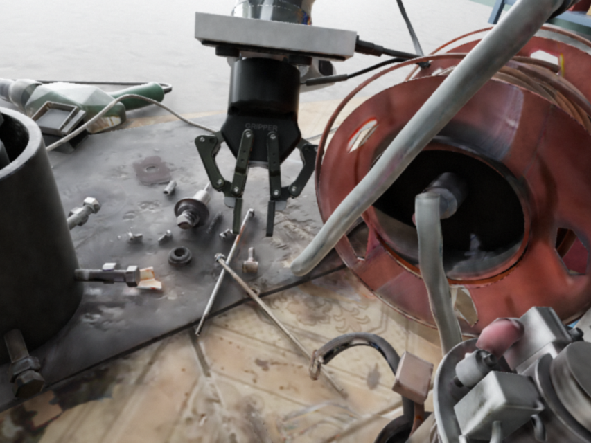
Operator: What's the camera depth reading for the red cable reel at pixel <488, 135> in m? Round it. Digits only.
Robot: 0.26
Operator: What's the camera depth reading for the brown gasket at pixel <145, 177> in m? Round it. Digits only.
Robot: 0.51
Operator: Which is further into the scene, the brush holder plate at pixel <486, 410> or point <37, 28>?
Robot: point <37, 28>
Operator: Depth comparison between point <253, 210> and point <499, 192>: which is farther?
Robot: point <253, 210>
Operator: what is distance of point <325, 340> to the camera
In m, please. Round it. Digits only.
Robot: 0.37
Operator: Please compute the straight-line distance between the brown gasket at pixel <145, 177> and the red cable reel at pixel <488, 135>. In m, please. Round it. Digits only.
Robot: 0.41
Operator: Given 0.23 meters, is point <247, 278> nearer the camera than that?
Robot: No
